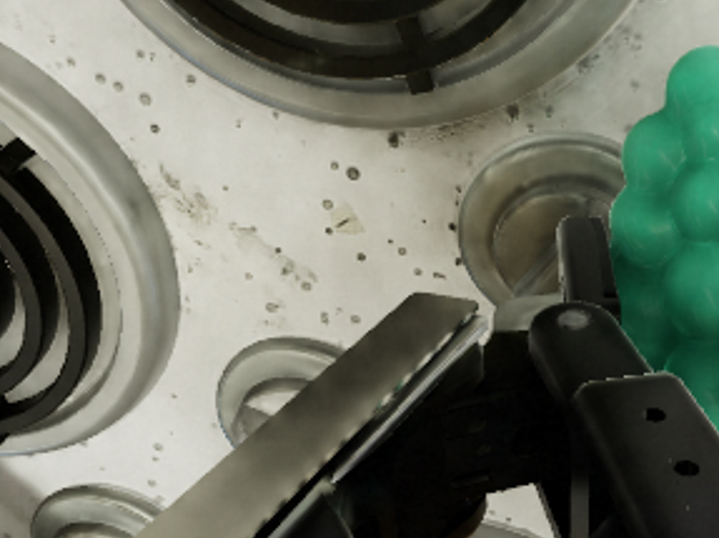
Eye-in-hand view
<question>Which one is more distant from the lens: the spot at pixel <537, 201> or the spot at pixel <359, 506>?</question>
<answer>the spot at pixel <537, 201></answer>
<question>Depth estimate for the spot at pixel <632, 269>, please. Use inches.</question>
<answer>5.8 in</answer>
<question>How far back from the lens is the spot at pixel <103, 346>? Use inches.</question>
<answer>10.8 in</answer>
